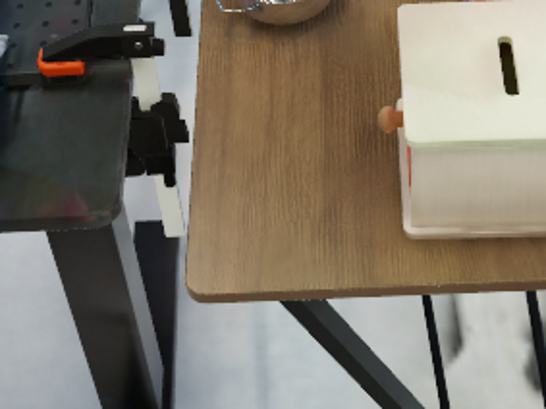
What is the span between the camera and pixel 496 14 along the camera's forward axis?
3.073 ft

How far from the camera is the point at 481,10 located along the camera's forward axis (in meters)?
0.941

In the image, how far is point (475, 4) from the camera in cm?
94.6

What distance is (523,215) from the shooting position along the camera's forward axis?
918mm

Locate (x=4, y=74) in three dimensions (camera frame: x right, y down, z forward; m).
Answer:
(-0.221, -0.107, 1.011)

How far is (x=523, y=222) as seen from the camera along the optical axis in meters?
0.924

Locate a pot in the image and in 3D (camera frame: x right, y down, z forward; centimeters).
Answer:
(276,14), at (0.3, -16.9, 109.6)

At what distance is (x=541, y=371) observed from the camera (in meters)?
1.559

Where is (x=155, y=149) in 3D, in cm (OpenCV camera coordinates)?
(-10.4, -4.8, 108.4)

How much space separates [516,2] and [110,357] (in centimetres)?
78.6

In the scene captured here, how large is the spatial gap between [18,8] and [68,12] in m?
0.046

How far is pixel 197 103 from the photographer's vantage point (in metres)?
1.049

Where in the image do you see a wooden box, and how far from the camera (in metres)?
(467,128), 0.859 metres

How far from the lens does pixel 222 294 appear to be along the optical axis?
2.996 ft

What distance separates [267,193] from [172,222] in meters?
0.218

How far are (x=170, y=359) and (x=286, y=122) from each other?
29.45 inches
